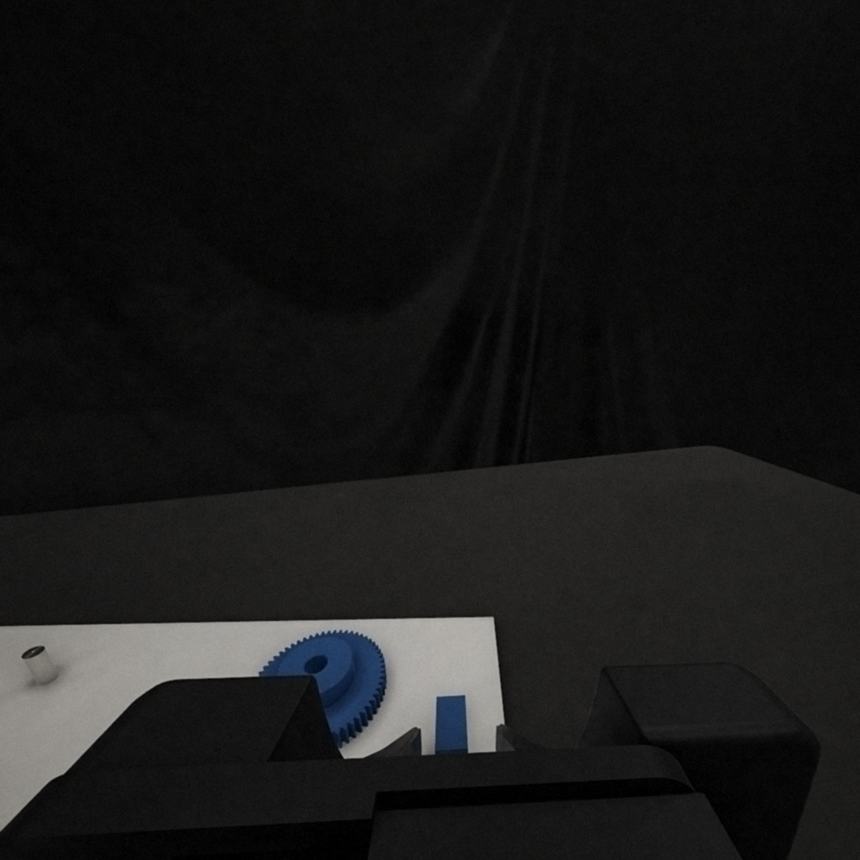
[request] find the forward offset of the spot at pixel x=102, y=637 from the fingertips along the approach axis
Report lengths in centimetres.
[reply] roughly 8.9 centimetres
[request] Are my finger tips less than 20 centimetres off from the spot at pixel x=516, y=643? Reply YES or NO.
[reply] YES
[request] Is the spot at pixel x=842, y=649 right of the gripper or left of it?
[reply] right
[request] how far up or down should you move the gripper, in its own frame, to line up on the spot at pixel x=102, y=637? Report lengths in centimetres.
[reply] down by 2.1 centimetres
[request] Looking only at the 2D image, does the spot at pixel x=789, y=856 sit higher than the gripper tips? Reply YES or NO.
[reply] NO
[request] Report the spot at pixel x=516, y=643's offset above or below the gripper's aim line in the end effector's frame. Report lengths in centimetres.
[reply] down by 2.8 centimetres
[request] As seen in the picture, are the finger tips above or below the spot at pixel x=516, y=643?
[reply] below
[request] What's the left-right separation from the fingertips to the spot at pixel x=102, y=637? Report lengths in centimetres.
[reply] left by 20.5 centimetres
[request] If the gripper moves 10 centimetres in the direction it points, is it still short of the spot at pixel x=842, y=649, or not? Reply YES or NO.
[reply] NO
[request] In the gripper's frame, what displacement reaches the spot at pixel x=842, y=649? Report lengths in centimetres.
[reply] right by 22.3 centimetres / down by 2.9 centimetres / forward by 6.6 centimetres
